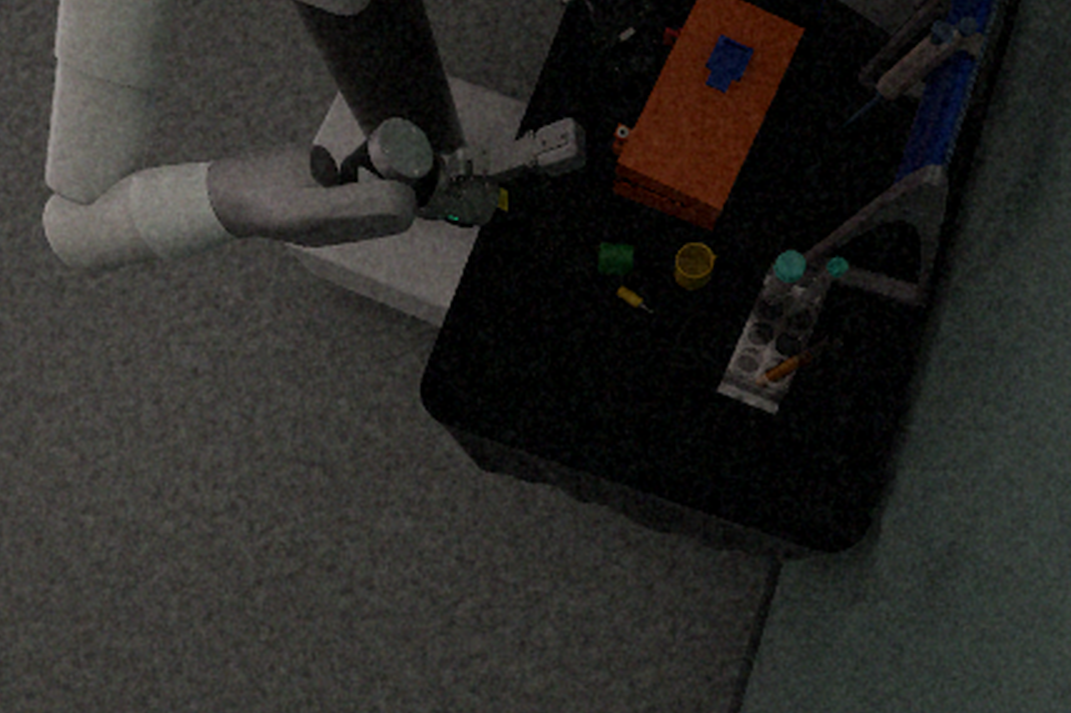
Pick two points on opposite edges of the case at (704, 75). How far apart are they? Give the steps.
True size: about 28.9 cm
Opposite edges: (645, 204), (739, 0)
Size in the image = sqrt((739 - 645)^2 + (204 - 0)^2) = 225 px
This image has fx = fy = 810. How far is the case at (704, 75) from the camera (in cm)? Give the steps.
Distance from the camera = focal length * true size / size in the image = 810 * 28.9 / 225 = 104.0 cm
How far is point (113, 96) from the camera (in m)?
0.748
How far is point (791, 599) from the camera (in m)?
1.418
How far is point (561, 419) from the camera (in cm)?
105.1
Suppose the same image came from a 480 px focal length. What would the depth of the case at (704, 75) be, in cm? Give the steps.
Distance from the camera = focal length * true size / size in the image = 480 * 28.9 / 225 = 61.7 cm
